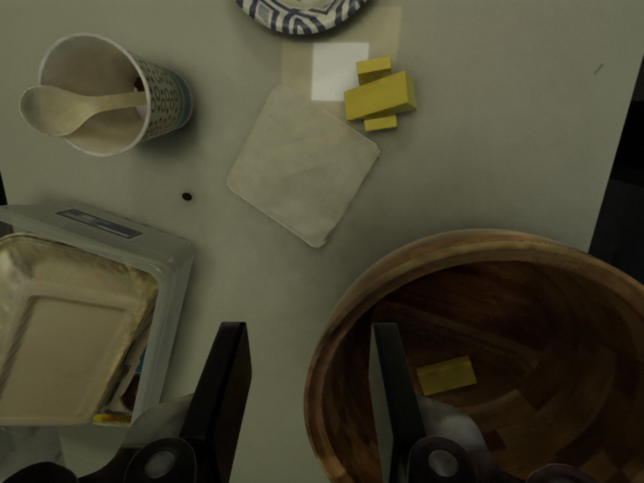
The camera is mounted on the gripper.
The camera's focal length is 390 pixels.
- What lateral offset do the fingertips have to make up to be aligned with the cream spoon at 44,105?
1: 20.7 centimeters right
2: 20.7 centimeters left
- 2
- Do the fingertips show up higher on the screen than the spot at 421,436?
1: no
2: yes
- 2
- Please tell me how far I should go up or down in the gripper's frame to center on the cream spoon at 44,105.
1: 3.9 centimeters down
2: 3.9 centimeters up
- 2
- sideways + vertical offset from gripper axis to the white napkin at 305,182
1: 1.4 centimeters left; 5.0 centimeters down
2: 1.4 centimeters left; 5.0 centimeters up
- 1
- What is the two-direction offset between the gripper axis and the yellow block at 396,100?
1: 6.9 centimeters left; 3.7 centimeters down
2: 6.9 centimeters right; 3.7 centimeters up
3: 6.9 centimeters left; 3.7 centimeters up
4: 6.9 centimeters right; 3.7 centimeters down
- 2
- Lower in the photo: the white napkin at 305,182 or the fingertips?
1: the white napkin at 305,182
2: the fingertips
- 2
